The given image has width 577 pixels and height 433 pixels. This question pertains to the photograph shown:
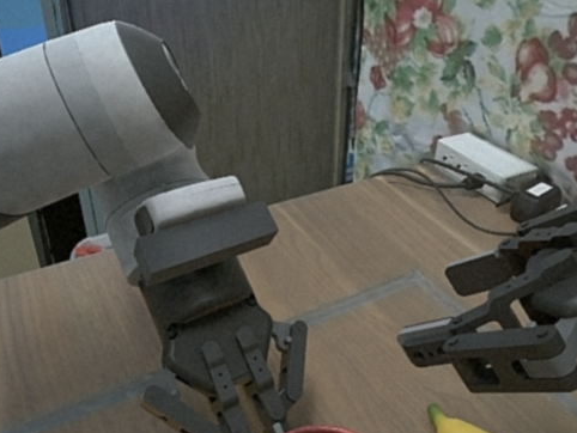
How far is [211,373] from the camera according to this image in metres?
0.410

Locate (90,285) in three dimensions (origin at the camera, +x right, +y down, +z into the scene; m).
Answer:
(-0.209, 0.073, 0.647)

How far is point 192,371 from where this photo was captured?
1.356 ft

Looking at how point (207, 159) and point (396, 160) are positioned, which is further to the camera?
point (207, 159)

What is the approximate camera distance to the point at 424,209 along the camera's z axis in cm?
77.7

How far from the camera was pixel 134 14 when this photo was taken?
1739 millimetres

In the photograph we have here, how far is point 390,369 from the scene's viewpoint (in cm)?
54.0

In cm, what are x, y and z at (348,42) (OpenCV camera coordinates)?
(22.2, -63.7, 208.0)

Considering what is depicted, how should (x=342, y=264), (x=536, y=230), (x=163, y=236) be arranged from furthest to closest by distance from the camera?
(x=342, y=264), (x=163, y=236), (x=536, y=230)

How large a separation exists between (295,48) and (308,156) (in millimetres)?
449

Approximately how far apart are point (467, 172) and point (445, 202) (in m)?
0.052

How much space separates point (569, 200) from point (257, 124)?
148.9cm

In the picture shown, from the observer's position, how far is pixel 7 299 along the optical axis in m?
0.629

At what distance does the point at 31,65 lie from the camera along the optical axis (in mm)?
359

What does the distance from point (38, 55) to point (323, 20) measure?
1810 mm

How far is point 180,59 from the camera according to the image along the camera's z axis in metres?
1.870

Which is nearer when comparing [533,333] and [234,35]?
[533,333]
